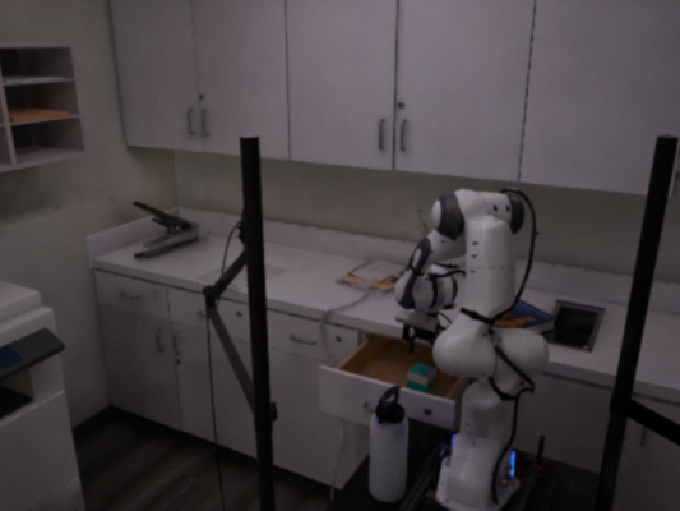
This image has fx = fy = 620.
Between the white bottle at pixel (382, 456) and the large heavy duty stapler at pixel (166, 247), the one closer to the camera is the white bottle.
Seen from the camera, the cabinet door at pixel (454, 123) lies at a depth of 2.1 meters.
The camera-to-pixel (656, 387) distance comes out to 1.8 meters.
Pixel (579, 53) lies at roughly 1.8 meters from the camera.
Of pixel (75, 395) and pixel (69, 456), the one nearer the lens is pixel (69, 456).
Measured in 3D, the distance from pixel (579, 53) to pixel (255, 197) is 1.3 meters.
